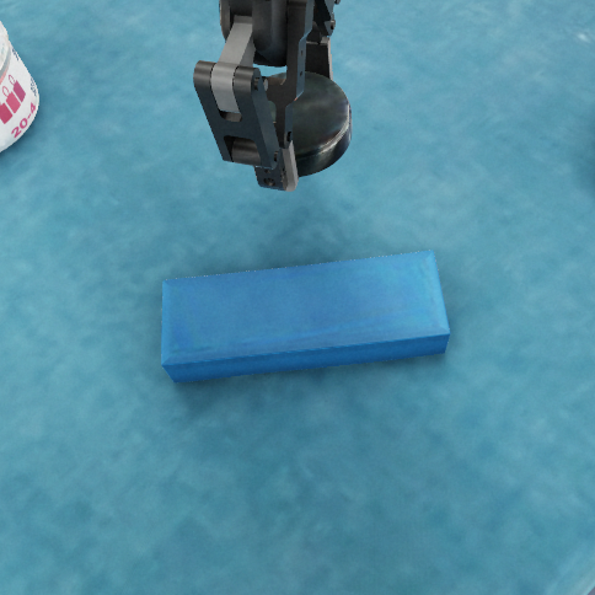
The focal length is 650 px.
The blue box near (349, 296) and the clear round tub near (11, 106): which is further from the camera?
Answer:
clear round tub
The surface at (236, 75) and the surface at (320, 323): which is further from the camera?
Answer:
surface at (320, 323)
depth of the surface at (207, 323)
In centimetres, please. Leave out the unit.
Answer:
36.9
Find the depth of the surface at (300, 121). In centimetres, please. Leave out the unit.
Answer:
35.0
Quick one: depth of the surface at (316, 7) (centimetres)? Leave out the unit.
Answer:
32.1
